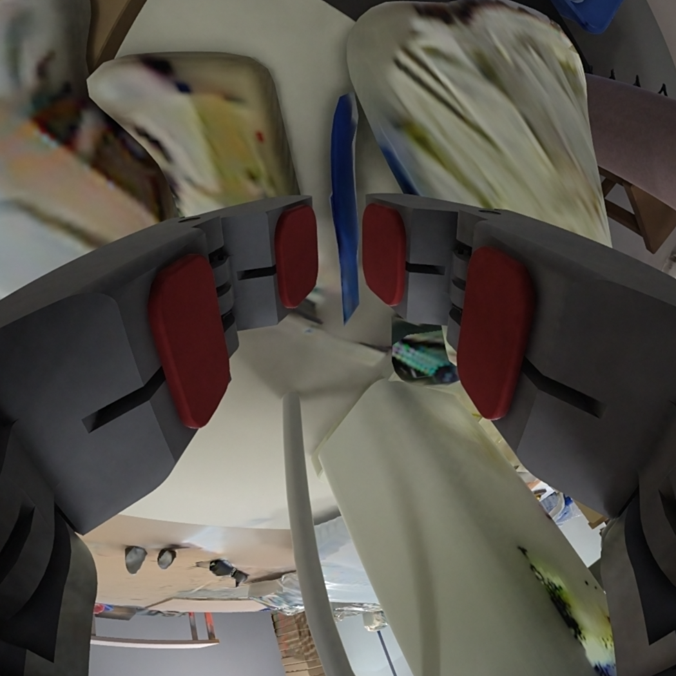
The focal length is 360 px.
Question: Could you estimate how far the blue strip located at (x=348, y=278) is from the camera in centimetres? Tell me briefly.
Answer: Looks like 16.8 cm.

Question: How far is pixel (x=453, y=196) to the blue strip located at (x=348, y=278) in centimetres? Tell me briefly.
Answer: roughly 6.3 cm

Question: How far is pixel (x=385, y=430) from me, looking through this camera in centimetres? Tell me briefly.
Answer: Looks like 24.4 cm.

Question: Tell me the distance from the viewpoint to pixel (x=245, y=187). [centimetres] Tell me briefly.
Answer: Its depth is about 15.0 cm.

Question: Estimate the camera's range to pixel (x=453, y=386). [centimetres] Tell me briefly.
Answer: Pixel (x=453, y=386) sits about 30.2 cm away.

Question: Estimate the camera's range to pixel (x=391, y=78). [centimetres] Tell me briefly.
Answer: Around 13.4 cm.

